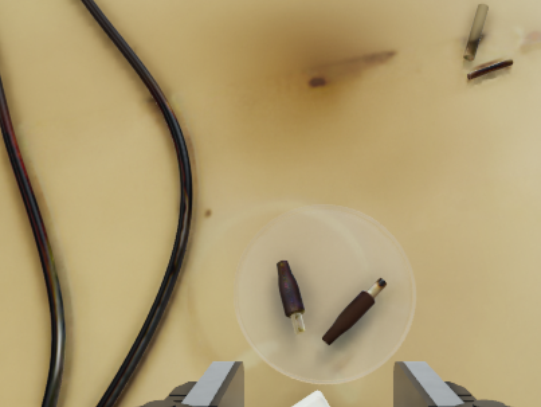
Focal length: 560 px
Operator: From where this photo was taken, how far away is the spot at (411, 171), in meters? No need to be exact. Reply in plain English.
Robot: Along the camera's viewing axis, the spot at (411, 171) is 0.32 meters out.
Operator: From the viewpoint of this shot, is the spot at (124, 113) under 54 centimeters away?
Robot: Yep.
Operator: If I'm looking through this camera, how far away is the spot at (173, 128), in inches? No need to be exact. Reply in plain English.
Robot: The distance from the camera to the spot at (173, 128) is 13 inches.
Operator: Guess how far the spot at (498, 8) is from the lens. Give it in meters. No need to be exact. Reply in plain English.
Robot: The spot at (498, 8) is at a depth of 0.36 meters.
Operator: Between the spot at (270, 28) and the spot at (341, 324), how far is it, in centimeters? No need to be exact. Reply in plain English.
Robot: The segment joining the spot at (341, 324) and the spot at (270, 28) has a length of 19 centimeters.
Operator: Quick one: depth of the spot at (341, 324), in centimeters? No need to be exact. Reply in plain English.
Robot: The spot at (341, 324) sits 28 centimeters from the camera.
